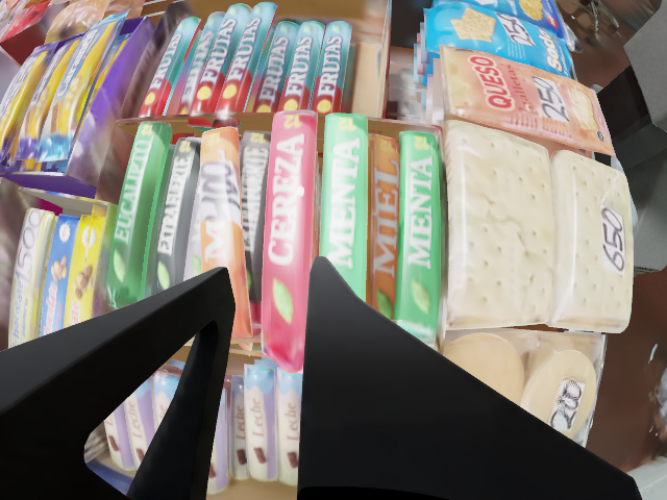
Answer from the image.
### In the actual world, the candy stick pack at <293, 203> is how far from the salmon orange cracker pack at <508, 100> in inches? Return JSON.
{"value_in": 5}

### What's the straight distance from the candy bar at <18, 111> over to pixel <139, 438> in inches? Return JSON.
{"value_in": 9}

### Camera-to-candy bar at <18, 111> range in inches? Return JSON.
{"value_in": 5}

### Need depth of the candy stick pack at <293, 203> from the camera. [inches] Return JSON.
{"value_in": 5}

